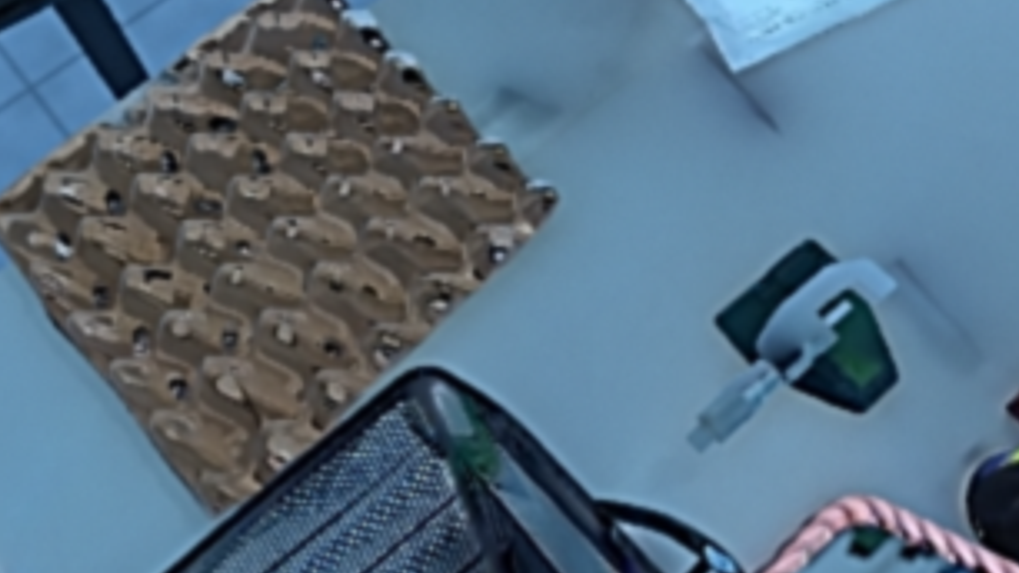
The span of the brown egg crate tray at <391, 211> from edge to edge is 32.5 cm.
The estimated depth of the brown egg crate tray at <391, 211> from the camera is 80.1 cm.
